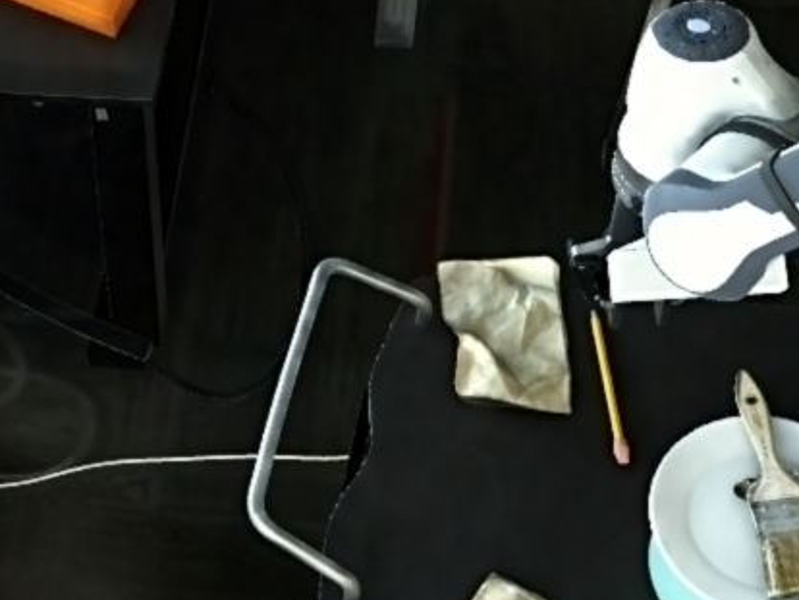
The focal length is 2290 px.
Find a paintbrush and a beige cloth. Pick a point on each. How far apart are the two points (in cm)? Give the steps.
Paintbrush: pixel (782, 518), depth ≈ 184.0 cm
Beige cloth: pixel (523, 344), depth ≈ 203.4 cm
Difference across the image ≈ 23.9 cm
Depth difference = 203.4 - 184.0 = 19.4 cm
Distance = sqrt(difference across the image^2 + depth difference^2) = sqrt(23.9^2 + 19.4^2) = 30.8 cm
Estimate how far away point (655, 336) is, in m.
2.057
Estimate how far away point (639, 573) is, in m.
1.903
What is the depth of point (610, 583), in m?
1.896
